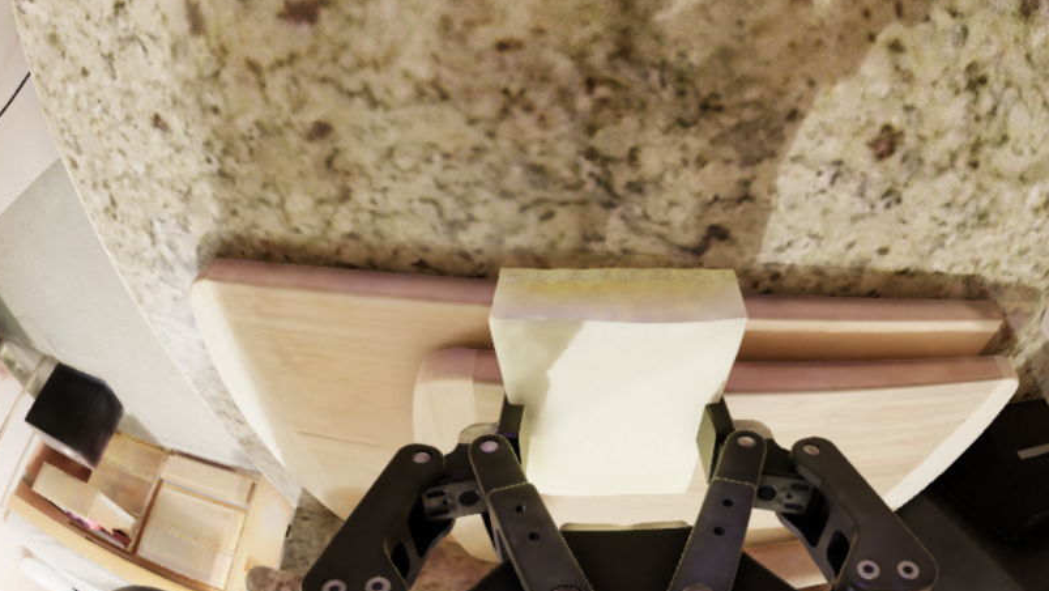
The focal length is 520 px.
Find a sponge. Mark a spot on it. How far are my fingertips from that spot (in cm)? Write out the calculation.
Where the fingertips would meet: at (611, 388), depth ≈ 18.5 cm
Sponge: at (601, 399), depth ≈ 15.6 cm
Forward = object depth - fingertip depth = 15.6 - 18.5 = -2.9 cm
Right of the fingertips ≈ -0.4 cm
Down from the fingertips ≈ -0.5 cm
Straight-line distance = sqrt(forward^2 + right^2 + down^2) = sqrt((-2.9)^2 + (-0.4)^2 + (-0.5)^2) = 3.0 cm
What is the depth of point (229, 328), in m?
0.219
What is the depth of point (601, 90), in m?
0.163
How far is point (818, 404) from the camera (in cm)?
22.1
